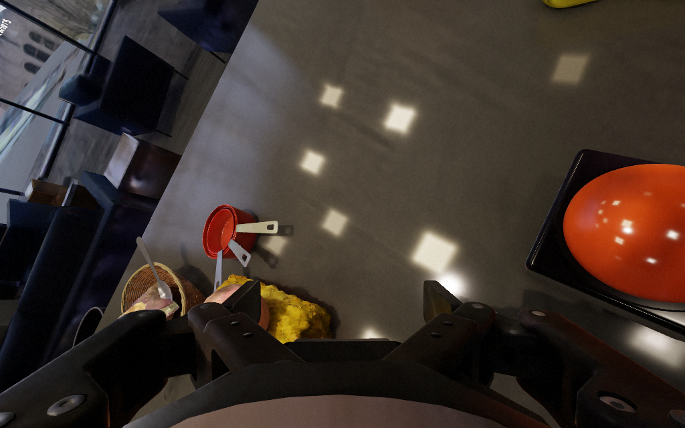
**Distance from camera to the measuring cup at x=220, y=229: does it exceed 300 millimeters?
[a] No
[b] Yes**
b

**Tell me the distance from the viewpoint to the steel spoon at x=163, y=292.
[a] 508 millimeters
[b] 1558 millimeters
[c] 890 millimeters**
a

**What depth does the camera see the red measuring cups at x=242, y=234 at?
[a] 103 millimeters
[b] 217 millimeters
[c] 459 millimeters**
c

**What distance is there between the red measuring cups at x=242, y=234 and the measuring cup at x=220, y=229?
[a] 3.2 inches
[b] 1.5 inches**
a

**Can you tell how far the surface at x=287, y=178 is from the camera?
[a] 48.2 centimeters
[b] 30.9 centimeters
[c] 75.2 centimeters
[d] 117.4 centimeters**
a

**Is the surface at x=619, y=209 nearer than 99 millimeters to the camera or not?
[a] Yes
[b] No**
b

